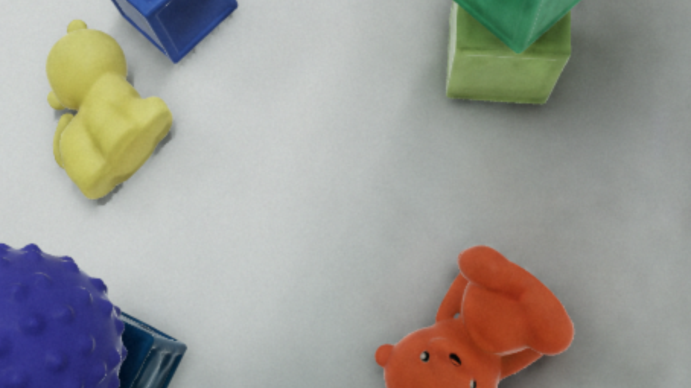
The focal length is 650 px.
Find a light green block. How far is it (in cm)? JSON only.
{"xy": [528, 79], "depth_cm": 33.4}
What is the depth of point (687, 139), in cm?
34.3
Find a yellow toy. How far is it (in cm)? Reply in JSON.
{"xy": [84, 85], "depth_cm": 35.4}
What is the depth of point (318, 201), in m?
0.353
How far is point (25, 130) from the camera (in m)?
0.388
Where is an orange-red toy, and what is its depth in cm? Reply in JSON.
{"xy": [452, 382], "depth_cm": 27.9}
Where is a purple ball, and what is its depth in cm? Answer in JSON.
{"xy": [2, 318], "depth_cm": 21.6}
